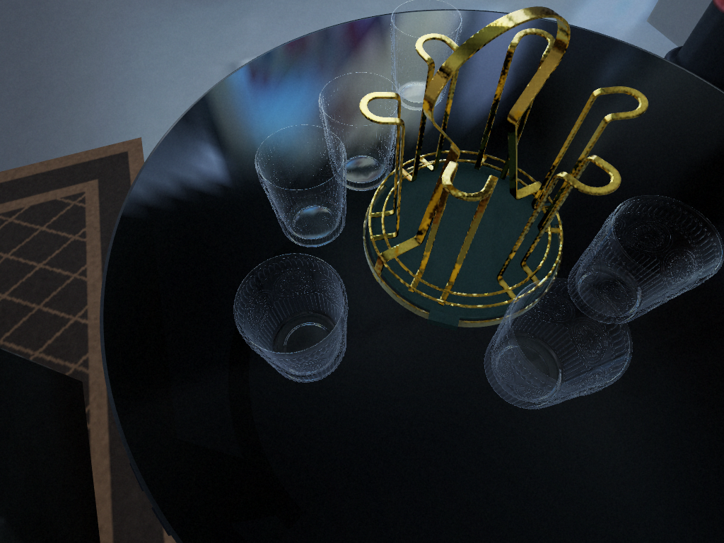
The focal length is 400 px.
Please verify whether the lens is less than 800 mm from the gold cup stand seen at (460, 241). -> yes
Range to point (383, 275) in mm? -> 385 mm
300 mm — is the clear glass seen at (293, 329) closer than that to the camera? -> no
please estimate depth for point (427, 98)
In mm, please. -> 241 mm
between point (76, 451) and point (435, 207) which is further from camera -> point (76, 451)
